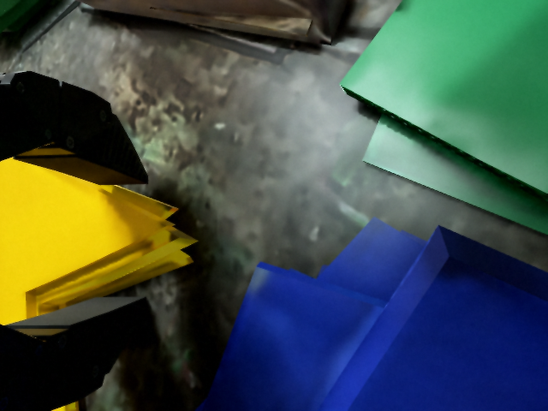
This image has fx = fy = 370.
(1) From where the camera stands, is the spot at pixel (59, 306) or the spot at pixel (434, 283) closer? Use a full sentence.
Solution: Between the spot at pixel (59, 306) and the spot at pixel (434, 283), the one more in the foreground is the spot at pixel (434, 283).
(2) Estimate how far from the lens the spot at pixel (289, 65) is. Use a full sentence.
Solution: In this image, the depth of the spot at pixel (289, 65) is roughly 0.185 m.
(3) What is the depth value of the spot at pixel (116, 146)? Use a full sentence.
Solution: The range from the camera to the spot at pixel (116, 146) is 0.166 m.
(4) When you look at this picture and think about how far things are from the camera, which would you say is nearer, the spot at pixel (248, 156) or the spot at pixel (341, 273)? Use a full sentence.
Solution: Between the spot at pixel (248, 156) and the spot at pixel (341, 273), the one closer to the camera is the spot at pixel (341, 273).
